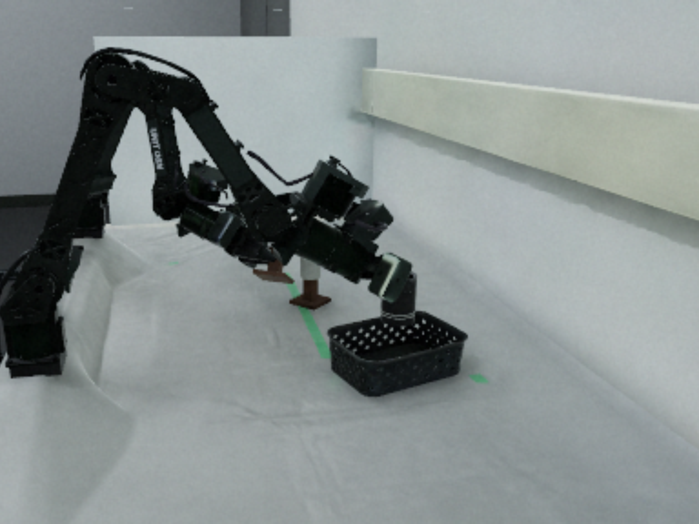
<question>Report the point-to-point distance between the post @ column 273, row 273 and the black basket @ column 370, row 368.
Options: 0.294 metres | 0.142 metres</question>
<answer>0.294 metres</answer>
<question>How much distance separates the camera from the black basket @ column 370, row 368?
Options: 1.552 metres | 4.102 metres | 2.523 metres | 0.955 metres</question>
<answer>0.955 metres</answer>
<question>What depth would a depth sensor at the camera report for the post @ column 273, row 273?
Options: 0.571 metres | 1.163 metres</question>
<answer>1.163 metres</answer>
<question>how far away is the surface at column 452, row 404 from the surface at column 590, row 344
Options: 0.830 metres | 0.460 metres | 0.254 metres</question>
<answer>0.254 metres</answer>
<question>What's the camera's distance to the surface at column 201, row 119?
Options: 0.795 metres | 1.473 metres | 2.729 metres</question>
<answer>0.795 metres</answer>
<question>How far off is the surface at column 443, row 459 from the surface at column 408, row 13?
Options: 1.210 metres | 2.073 metres | 0.706 metres | 0.412 metres</question>
<answer>1.210 metres</answer>
<question>I want the one farther from the camera, the surface at column 70, row 432 or the surface at column 523, row 6.
Options: the surface at column 70, row 432 | the surface at column 523, row 6</question>
<answer>the surface at column 523, row 6</answer>
